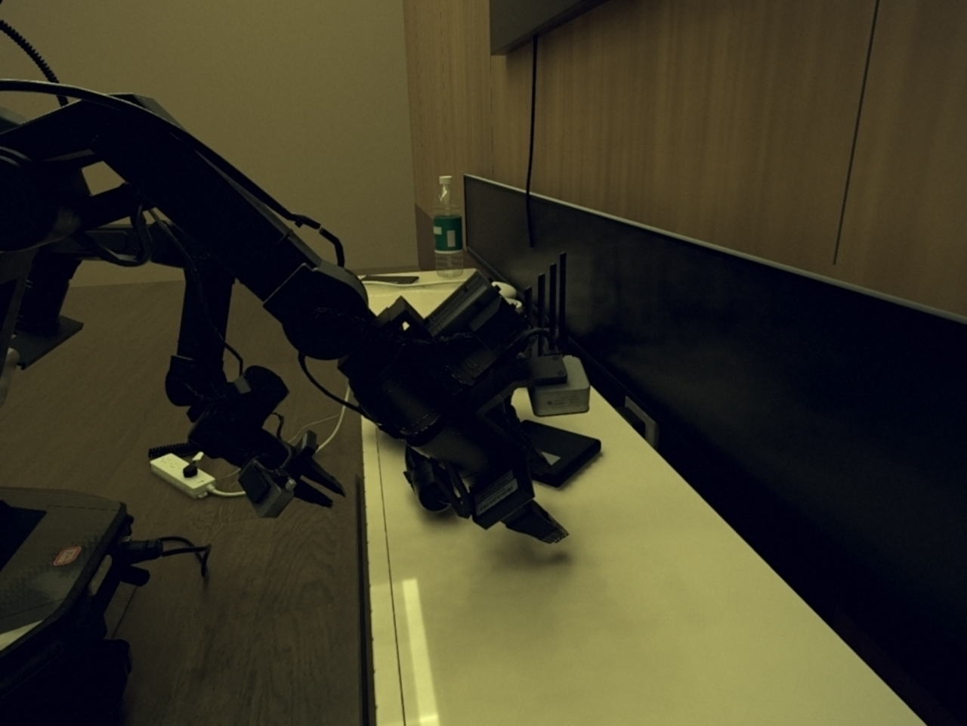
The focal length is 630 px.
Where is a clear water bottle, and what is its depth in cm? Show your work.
Location: (447, 203)
Opposite edges: (446, 183), (449, 277)
Apparent size = sqrt((449 - 446)**2 + (277 - 183)**2) = 94 px
Physical size ~ 21.9 cm
Depth = focal length * physical size / apparent size = 630 * 21.9 / 94 = 146.8 cm
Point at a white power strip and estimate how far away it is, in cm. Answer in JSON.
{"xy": [199, 488], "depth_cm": 142.0}
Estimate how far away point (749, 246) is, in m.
0.601
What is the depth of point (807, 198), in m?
0.517
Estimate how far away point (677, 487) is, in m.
0.609
